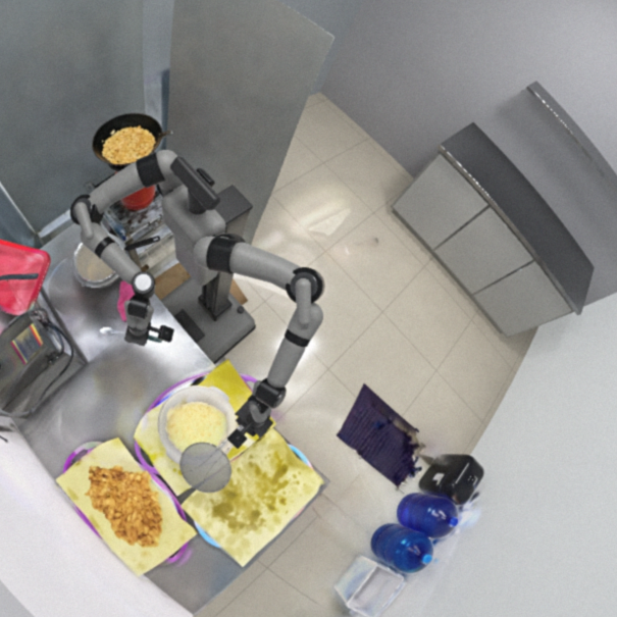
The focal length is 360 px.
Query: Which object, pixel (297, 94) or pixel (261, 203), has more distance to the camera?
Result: Pixel (261, 203).
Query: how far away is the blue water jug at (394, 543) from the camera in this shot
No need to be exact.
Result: Roughly 1.8 m.
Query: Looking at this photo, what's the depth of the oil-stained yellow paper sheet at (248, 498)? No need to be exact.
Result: Roughly 1.2 m.
